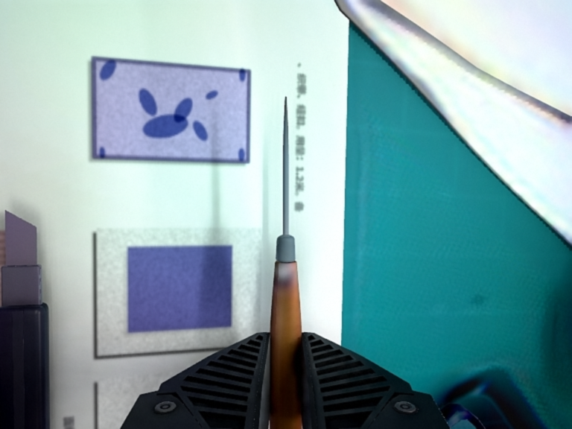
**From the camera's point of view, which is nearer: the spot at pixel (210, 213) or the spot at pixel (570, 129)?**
The spot at pixel (210, 213).

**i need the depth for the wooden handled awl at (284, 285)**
Around 13.9 centimeters.

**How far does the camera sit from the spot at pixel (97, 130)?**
Around 14.8 centimeters.

